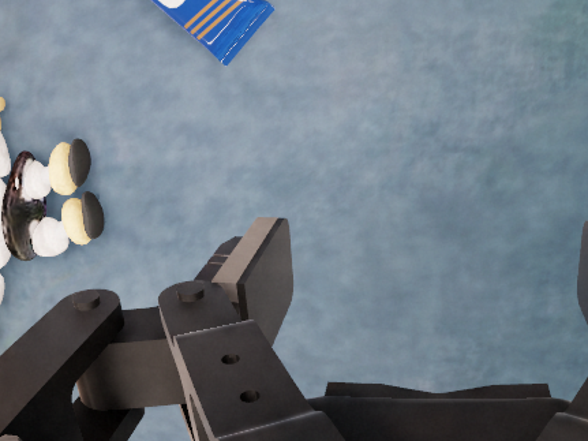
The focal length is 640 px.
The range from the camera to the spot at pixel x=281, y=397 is 76 mm.
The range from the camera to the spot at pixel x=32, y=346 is 98 mm.
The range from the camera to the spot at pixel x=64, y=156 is 488 mm.
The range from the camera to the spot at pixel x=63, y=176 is 488 mm.
